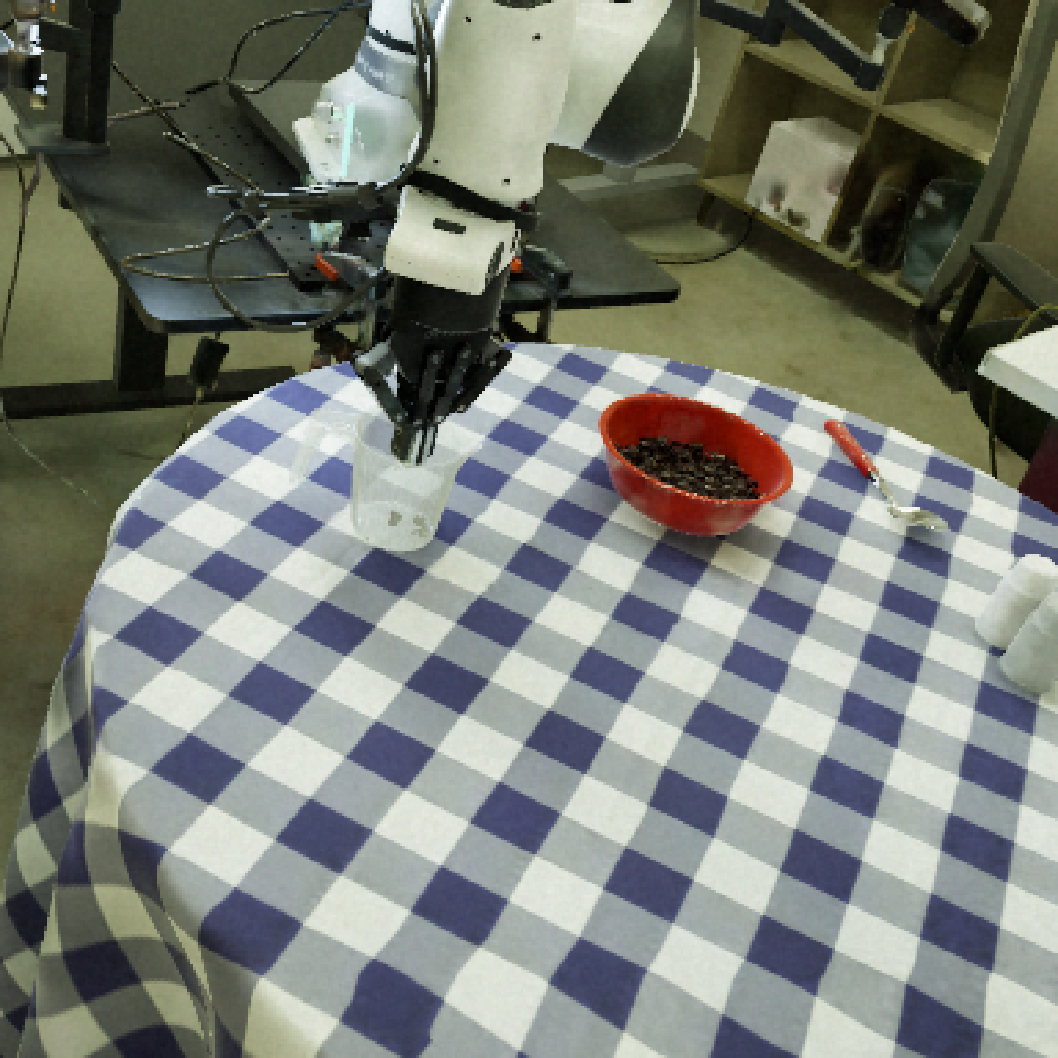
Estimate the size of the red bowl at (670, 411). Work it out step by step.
Actual size ~ 15.3 cm
Edges: (598, 420), (768, 505)
Size in the image = sqrt((768 - 598)**2 + (505 - 420)**2) = 190 px
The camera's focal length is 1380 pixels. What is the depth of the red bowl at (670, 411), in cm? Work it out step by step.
Depth = focal length * actual size / size in the image = 1380 * 15.3 / 190 = 111.1 cm
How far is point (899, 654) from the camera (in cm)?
104.6
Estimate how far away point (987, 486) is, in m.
1.289
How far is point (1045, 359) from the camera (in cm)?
155.0
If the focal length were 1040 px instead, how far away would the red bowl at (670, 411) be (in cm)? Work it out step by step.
Depth = focal length * actual size / size in the image = 1040 * 15.3 / 190 = 83.7 cm
